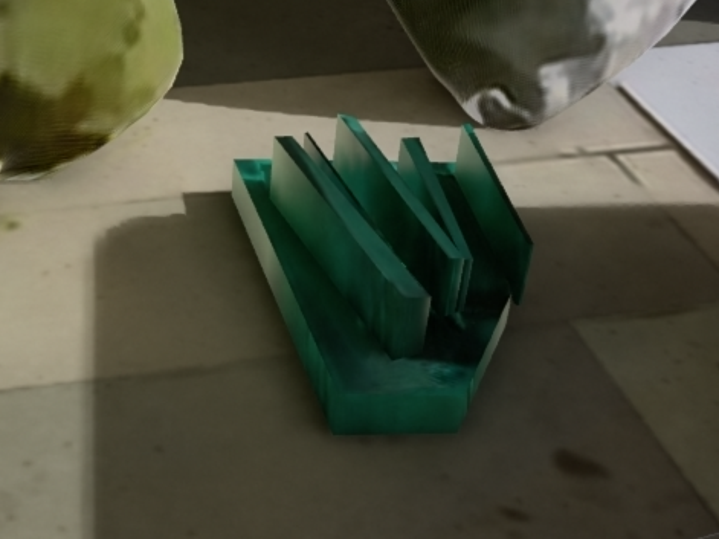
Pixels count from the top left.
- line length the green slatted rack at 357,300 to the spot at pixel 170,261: 0.137 meters
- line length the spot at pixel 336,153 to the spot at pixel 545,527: 0.294 meters
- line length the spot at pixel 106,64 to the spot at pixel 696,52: 0.522 meters
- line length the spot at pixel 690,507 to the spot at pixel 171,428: 0.259 meters
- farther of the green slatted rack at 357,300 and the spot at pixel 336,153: the spot at pixel 336,153
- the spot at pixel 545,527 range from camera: 0.657 meters
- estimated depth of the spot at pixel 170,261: 0.805 meters
